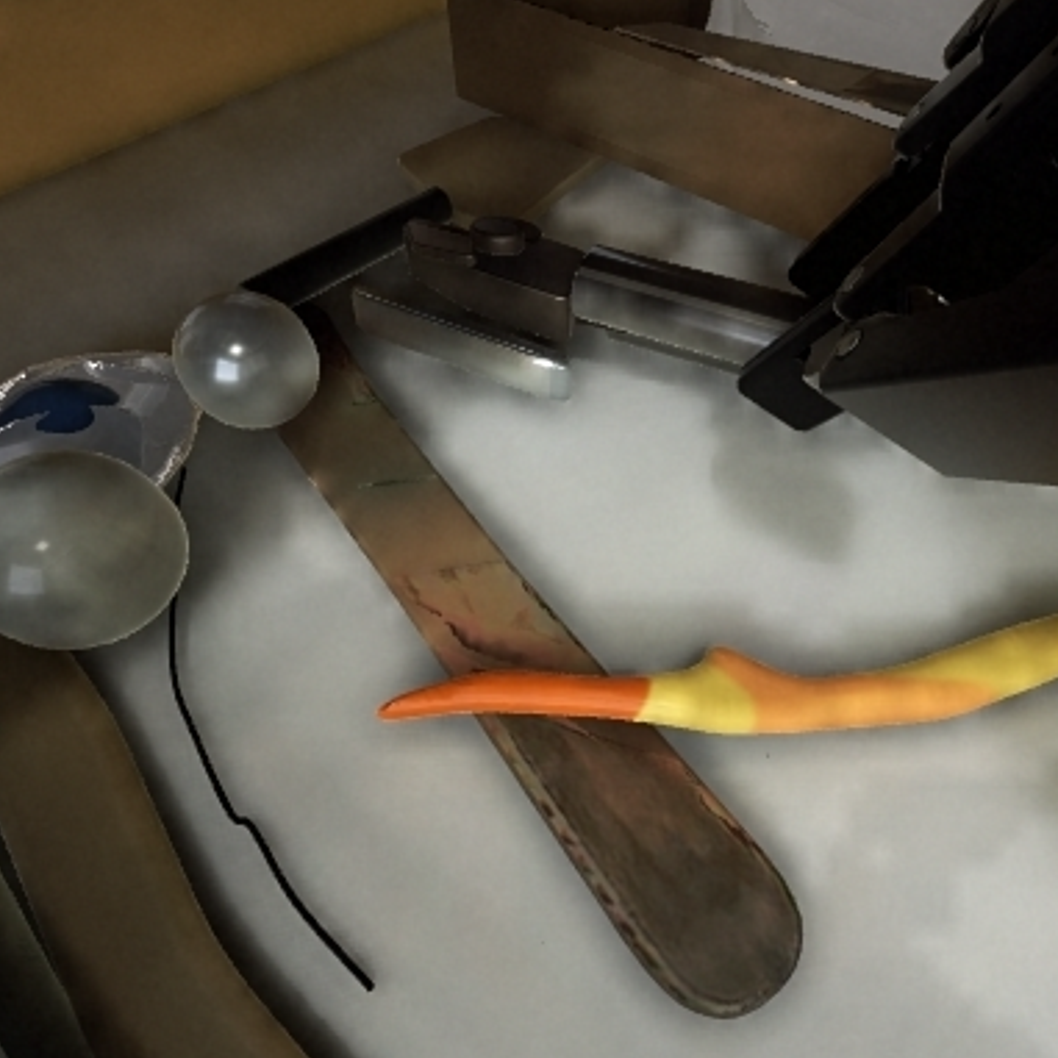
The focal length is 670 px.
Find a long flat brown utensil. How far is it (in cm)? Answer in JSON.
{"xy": [676, 887], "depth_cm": 12.1}
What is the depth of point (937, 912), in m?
0.122
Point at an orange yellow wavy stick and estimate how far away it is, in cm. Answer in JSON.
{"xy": [751, 695], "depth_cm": 13.4}
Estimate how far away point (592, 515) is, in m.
0.175
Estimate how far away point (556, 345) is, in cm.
21.2
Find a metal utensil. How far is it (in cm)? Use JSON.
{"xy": [567, 295], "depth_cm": 18.2}
